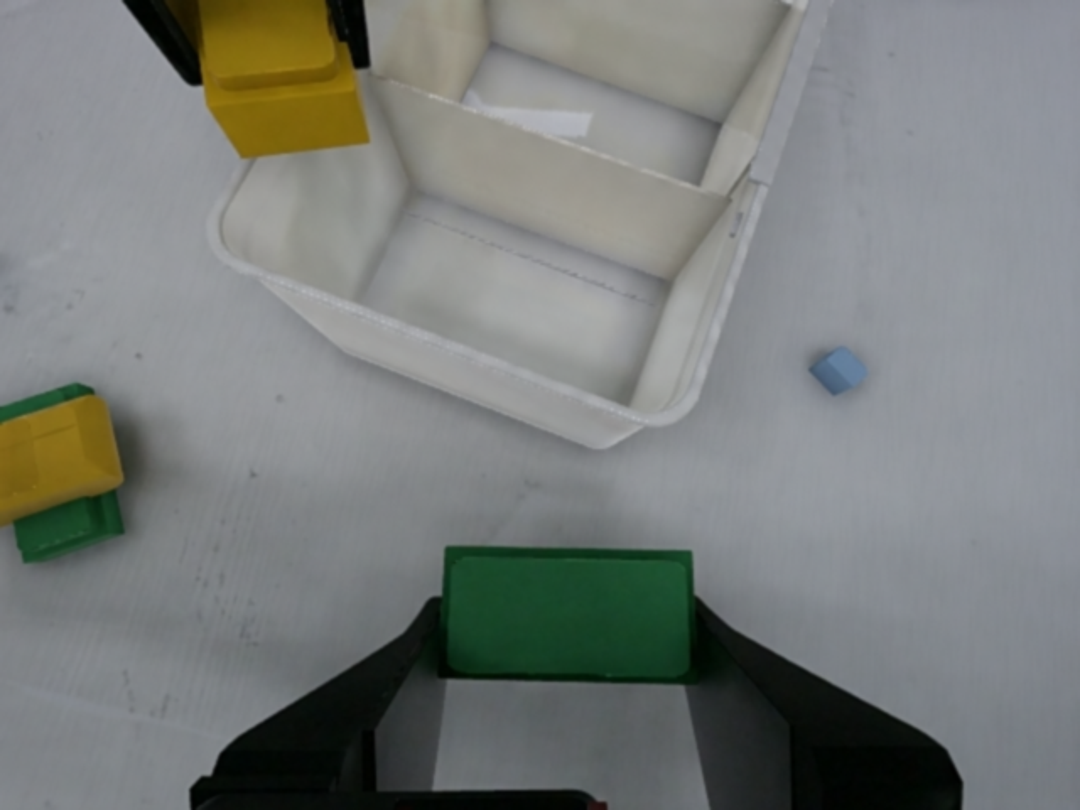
For the light blue toy brick at (x=842, y=375) versus the yellow toy brick at (x=43, y=459), the deeper object is the light blue toy brick.
The breadth of the light blue toy brick at (x=842, y=375) is about 17 mm.
Side to side, the width of the green toy brick at (x=598, y=606) is about 32 mm.
The green toy brick at (x=598, y=606) and the yellow toy brick at (x=43, y=459) sit about 201 mm from each other.
In camera coordinates, the green toy brick at (x=598, y=606) has a depth of 139 mm.
